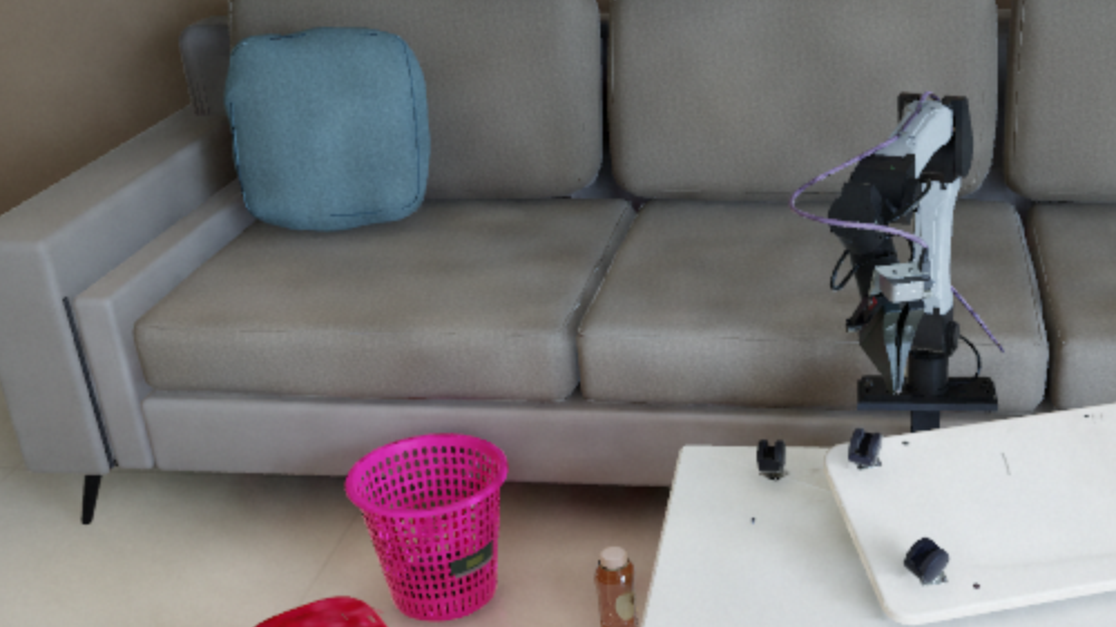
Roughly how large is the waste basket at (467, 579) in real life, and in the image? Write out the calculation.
Physical span ≈ 32.7 cm
Edges: (410, 437), (482, 606)
Span in pixels = √((482 − 410)² + (606 − 437)²) = 184 px
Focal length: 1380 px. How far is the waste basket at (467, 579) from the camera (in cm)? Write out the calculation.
Distance = focal length × physical span / span in pixels = 1380 × 32.7 / 184 = 245.3 cm
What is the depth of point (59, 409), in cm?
253.9
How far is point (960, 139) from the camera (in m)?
1.873
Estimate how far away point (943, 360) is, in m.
2.058
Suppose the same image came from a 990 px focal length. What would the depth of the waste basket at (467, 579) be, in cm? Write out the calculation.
Distance = focal length × physical span / span in pixels = 990 × 32.7 / 184 = 175.9 cm
